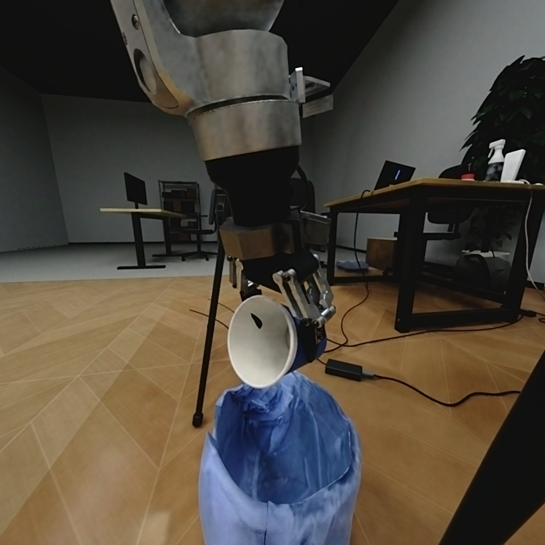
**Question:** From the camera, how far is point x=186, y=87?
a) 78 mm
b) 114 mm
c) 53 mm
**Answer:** b

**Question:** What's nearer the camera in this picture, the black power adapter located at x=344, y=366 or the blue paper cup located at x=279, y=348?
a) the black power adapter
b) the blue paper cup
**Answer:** b

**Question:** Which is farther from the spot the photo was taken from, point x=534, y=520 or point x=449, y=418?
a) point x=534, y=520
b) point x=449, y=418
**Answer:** b

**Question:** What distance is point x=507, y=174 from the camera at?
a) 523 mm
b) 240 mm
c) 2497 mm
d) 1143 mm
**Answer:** d

